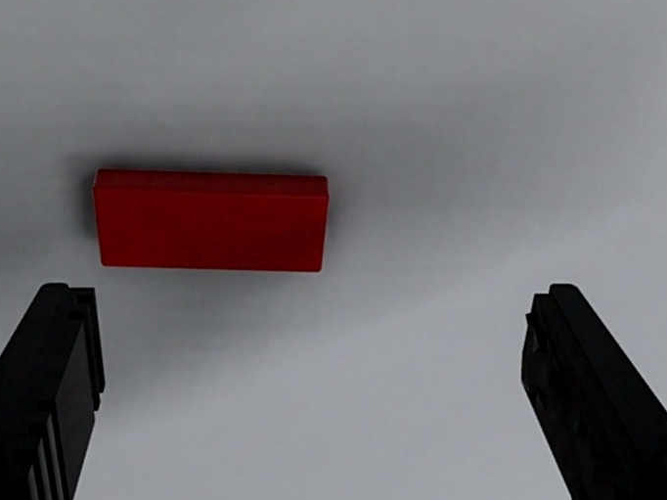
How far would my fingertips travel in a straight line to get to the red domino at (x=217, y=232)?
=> 0.048m.
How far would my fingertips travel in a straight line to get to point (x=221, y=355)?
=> 0.080m.
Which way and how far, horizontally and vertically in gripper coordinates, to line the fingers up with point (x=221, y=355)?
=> Left 0.017m, then down 0.047m.
